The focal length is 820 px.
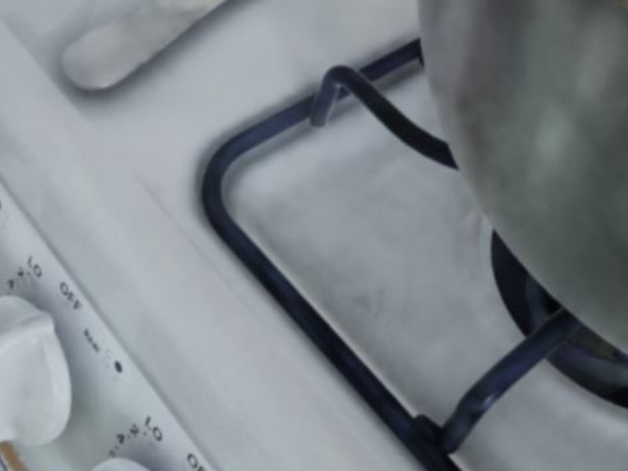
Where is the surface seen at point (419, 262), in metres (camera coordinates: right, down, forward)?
(0.036, 0.009, 0.281)

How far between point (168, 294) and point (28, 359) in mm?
57

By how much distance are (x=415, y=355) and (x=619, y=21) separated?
0.162m

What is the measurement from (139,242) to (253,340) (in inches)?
1.83

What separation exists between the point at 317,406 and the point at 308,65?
0.427ft

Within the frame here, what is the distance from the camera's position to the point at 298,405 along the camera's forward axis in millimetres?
220

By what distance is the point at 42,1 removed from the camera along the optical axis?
0.959 feet

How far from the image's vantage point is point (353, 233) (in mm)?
284

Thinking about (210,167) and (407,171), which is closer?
(210,167)

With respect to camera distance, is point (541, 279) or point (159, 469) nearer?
point (541, 279)

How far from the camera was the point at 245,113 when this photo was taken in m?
0.276

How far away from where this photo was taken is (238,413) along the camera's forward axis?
0.221m

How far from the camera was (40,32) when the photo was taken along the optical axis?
0.283 metres

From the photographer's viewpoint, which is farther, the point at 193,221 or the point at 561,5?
the point at 193,221

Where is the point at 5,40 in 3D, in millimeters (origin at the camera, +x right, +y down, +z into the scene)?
(-108, -68, 279)

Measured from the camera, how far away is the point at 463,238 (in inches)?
11.35

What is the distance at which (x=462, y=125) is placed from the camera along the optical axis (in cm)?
16.3
